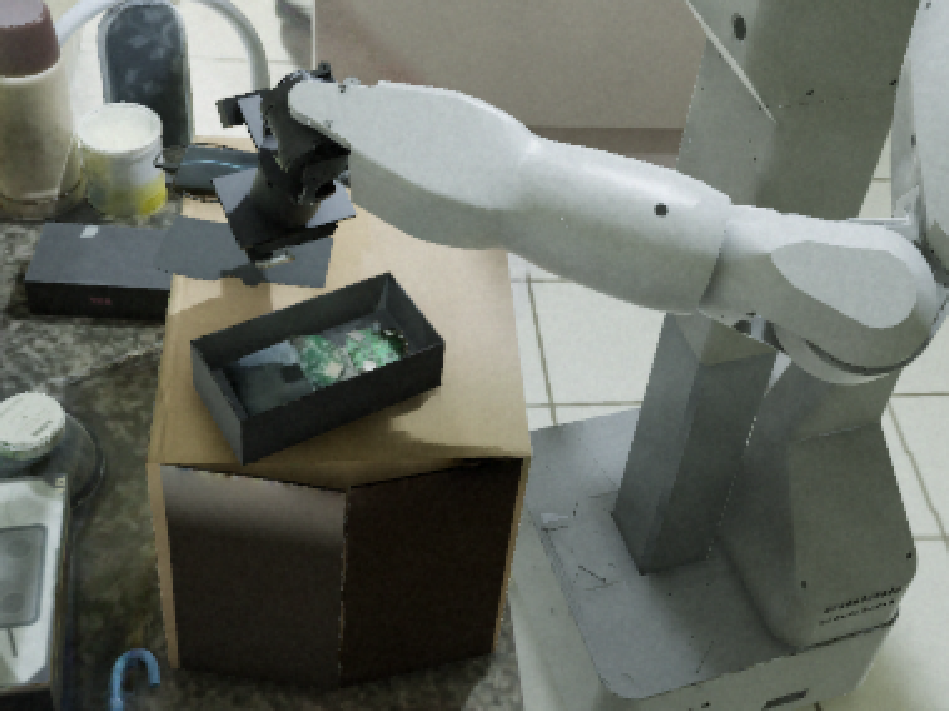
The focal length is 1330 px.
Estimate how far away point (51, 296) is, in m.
1.524
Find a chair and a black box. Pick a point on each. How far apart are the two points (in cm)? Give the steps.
Chair: pixel (159, 28), depth ≈ 180.2 cm
Black box: pixel (324, 314), depth ≈ 114.4 cm
Offset in the image plane ≈ 49.0 cm
Depth offset = 180.2 − 114.4 = 65.8 cm
Total distance = √(offset in the image plane² + depth offset²) = √(49.0² + 65.8²) = 82.0 cm
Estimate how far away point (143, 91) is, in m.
1.841
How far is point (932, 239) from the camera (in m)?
0.991
